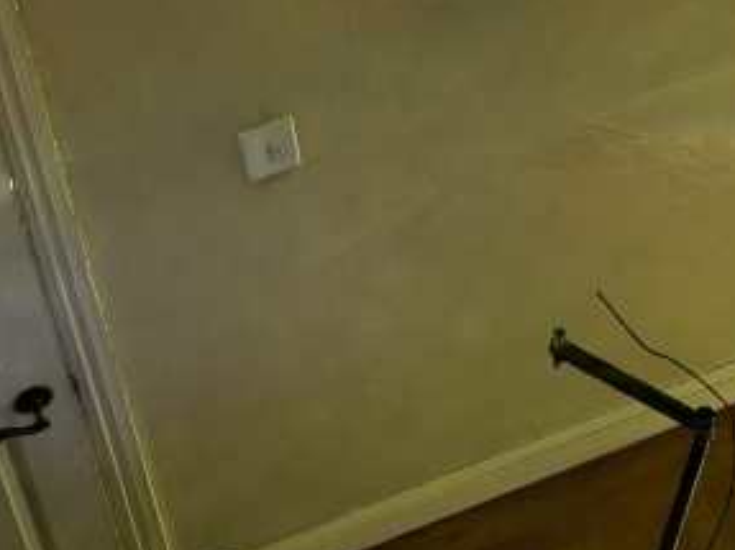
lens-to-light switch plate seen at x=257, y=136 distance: 15 ft
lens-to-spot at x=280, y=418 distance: 17 ft
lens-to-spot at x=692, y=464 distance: 14 ft
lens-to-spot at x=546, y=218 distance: 16 ft
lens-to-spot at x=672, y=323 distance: 18 ft
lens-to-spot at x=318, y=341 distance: 17 ft
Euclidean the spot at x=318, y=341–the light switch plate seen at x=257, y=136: 2 ft
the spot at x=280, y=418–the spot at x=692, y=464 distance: 3 ft
